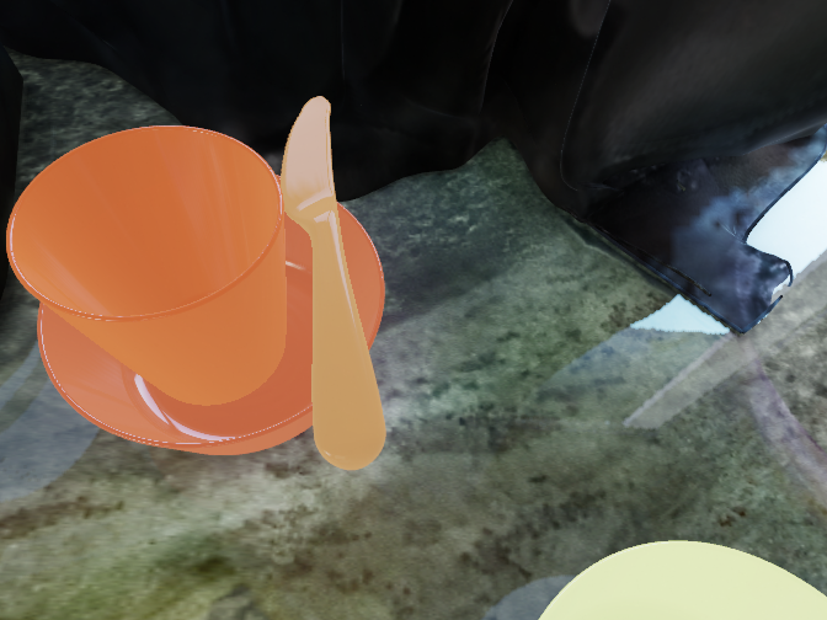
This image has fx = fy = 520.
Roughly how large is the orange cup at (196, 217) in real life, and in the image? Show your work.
Physical span ≈ 7.7 cm
Endpoints: (100, 346), (249, 147)
Span in the image = √((249 − 100)² + (346 − 147)²) = 249 px
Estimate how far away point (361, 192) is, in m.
0.279
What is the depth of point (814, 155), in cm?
32.2
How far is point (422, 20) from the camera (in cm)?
28.5
